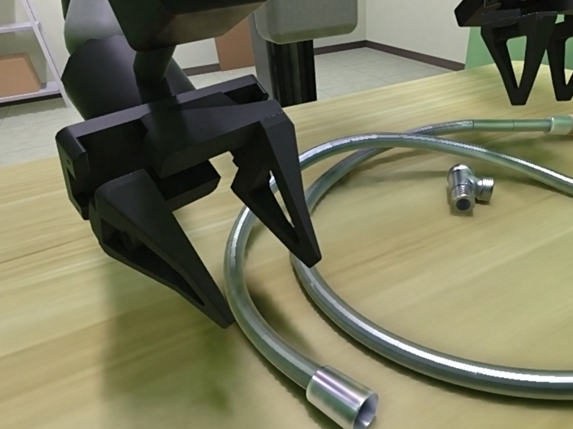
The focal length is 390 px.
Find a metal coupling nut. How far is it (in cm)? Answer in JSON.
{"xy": [335, 400], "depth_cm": 19.4}
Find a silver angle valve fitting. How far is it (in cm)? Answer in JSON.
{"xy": [464, 195], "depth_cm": 34.8}
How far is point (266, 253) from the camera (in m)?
0.329
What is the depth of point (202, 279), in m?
0.172
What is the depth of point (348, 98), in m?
0.665
